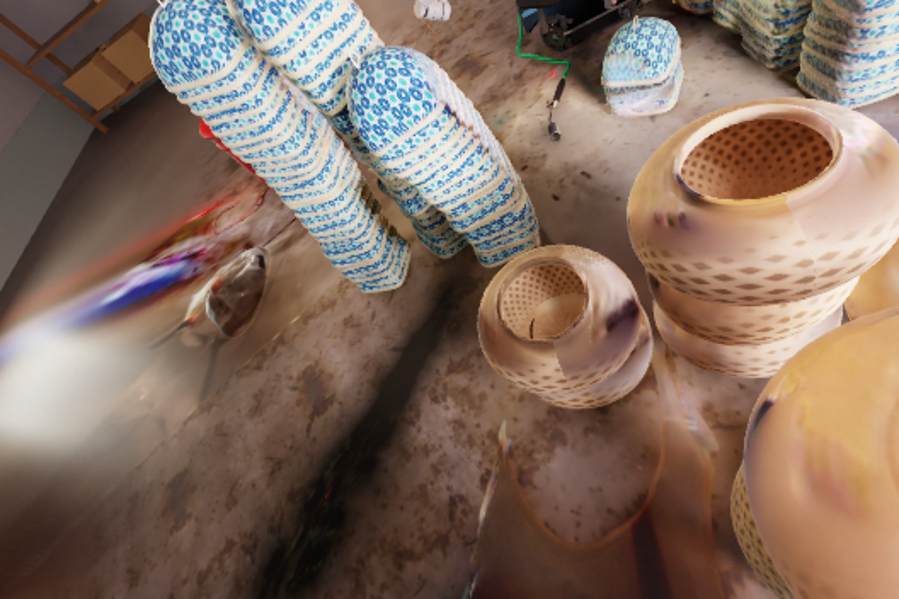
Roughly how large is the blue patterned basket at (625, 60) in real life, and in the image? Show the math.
Real size ≈ 20.2 cm
Opposite edges: (607, 49), (674, 58)
Size in pixels = √((674 - 607)² + (58 - 49)²) = 68 px
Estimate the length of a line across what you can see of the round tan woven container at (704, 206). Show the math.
Real size ≈ 31.2 cm
Opposite edges: (750, 100), (790, 302)
Size in pixels = √((790 - 750)² + (302 - 100)²) = 206 px
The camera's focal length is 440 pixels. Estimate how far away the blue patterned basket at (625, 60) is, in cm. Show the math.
Distance from the camera = focal length × real size / size in pixels = 440 × 20.2 / 68 = 130.7 cm
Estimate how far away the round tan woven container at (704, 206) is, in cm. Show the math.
Distance from the camera = focal length × real size / size in pixels = 440 × 31.2 / 206 = 66.6 cm
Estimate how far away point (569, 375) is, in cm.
85.3
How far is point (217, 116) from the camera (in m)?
1.089
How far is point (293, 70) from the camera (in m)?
0.951
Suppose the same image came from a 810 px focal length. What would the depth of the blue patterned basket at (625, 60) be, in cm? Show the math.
Distance from the camera = focal length × real size / size in pixels = 810 × 20.2 / 68 = 240.6 cm
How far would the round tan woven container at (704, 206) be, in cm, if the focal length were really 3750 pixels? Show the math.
Distance from the camera = focal length × real size / size in pixels = 3750 × 31.2 / 206 = 568.0 cm
